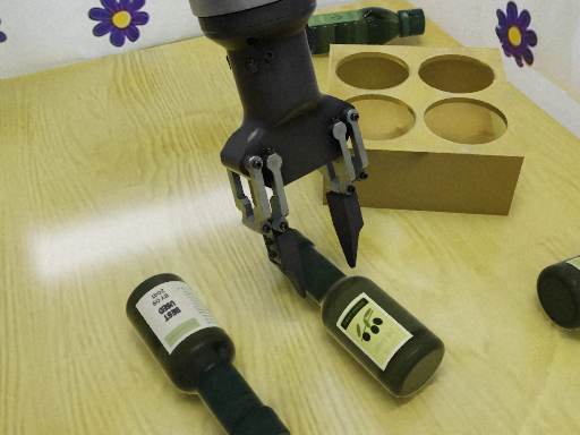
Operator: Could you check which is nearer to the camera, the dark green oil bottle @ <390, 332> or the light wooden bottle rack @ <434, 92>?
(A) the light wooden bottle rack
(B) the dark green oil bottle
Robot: (B) the dark green oil bottle
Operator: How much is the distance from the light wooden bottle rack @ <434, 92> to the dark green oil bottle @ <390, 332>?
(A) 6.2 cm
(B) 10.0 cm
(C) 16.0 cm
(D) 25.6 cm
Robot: (D) 25.6 cm
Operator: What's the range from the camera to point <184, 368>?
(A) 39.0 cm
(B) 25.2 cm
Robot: (A) 39.0 cm
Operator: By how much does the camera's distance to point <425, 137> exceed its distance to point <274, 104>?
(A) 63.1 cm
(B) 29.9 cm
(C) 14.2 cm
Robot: (C) 14.2 cm
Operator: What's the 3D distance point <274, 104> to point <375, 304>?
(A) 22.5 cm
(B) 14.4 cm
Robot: (B) 14.4 cm
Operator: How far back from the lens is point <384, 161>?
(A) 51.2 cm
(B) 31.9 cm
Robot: (A) 51.2 cm
